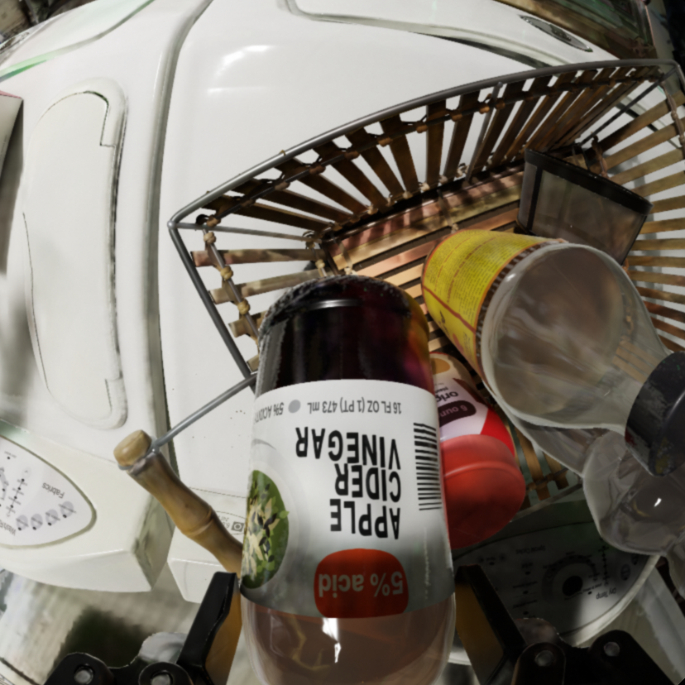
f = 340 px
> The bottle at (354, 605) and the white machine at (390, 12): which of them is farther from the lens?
white machine
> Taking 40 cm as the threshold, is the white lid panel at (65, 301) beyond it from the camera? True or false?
False
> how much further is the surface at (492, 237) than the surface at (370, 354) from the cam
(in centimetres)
4.5
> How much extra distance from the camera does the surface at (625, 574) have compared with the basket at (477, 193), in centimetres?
4.5
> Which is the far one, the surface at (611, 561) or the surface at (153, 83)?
surface at (611, 561)
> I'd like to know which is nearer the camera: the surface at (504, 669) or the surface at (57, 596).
surface at (504, 669)
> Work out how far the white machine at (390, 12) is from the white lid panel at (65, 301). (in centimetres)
36.5
